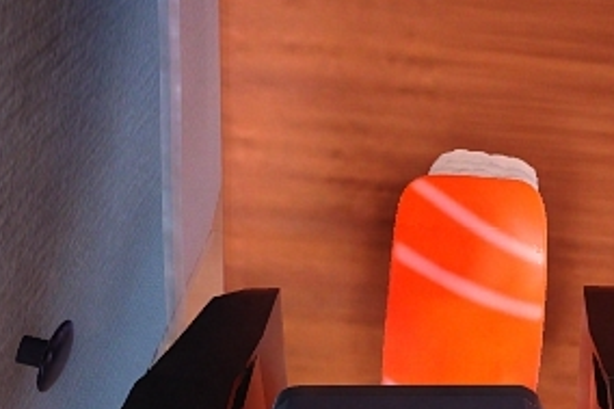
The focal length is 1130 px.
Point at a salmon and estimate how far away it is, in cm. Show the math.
Location: (481, 286)
Endpoints: (391, 265), (546, 274)
Size in pixels = sqrt((546 - 391)^2 + (274 - 265)^2) = 155 px
Physical size: about 2.8 cm
Distance = focal length * physical size / size in pixels = 1130 * 2.8 / 155 = 20.4 cm
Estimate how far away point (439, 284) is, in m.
0.20
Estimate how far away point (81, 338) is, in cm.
50.7
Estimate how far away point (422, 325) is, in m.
0.20
